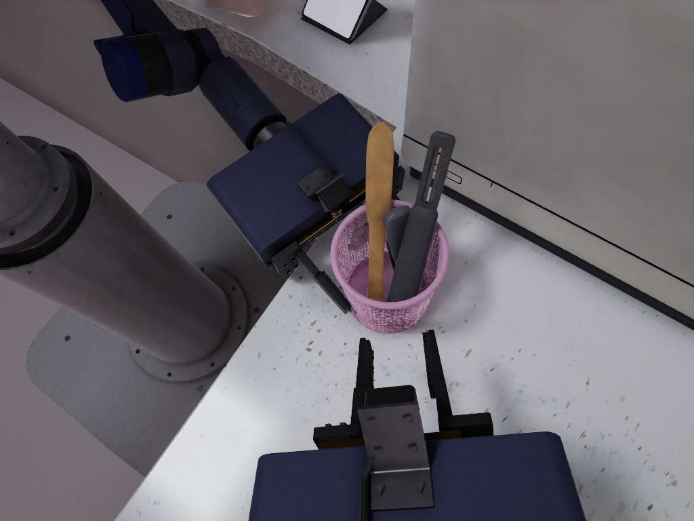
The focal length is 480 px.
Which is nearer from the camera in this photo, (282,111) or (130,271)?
(130,271)

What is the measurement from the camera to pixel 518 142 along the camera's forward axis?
349 mm

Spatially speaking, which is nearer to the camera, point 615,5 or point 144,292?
point 615,5

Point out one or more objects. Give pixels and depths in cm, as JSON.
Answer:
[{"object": "grey peeler", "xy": [421, 234], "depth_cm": 35.2}, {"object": "wooden spatula", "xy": [383, 178], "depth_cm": 35.2}]

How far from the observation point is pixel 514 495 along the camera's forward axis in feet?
0.674

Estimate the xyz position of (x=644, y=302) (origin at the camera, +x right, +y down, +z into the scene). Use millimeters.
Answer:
(254, 36, 413)

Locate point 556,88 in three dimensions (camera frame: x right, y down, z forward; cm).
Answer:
(12.7, -10.4, 29.2)

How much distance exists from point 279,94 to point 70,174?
0.308 metres

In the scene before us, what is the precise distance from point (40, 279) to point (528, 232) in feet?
1.726

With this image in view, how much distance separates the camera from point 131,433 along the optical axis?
927 mm

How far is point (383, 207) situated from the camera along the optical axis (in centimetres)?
36.4

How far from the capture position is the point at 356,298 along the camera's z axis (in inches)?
13.40

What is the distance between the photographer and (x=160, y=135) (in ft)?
3.972

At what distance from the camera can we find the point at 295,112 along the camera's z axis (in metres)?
0.724

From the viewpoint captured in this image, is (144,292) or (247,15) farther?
(144,292)

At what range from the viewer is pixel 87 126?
1.589 metres

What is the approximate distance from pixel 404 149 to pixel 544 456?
0.300m

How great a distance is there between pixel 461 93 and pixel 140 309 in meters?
0.559
